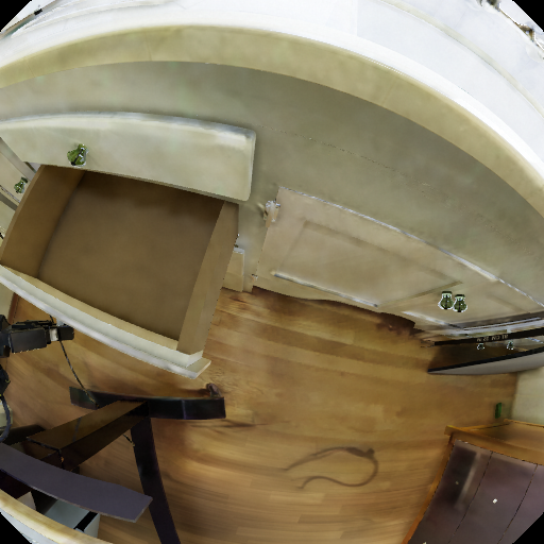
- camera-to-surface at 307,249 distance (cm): 43
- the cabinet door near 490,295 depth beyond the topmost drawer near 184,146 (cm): 16
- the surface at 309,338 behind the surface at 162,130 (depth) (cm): 75
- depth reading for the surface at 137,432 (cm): 67
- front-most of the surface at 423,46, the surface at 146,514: surface at 423,46
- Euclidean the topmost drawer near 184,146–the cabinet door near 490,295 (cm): 58
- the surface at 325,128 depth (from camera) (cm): 18
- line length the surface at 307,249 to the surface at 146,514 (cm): 132
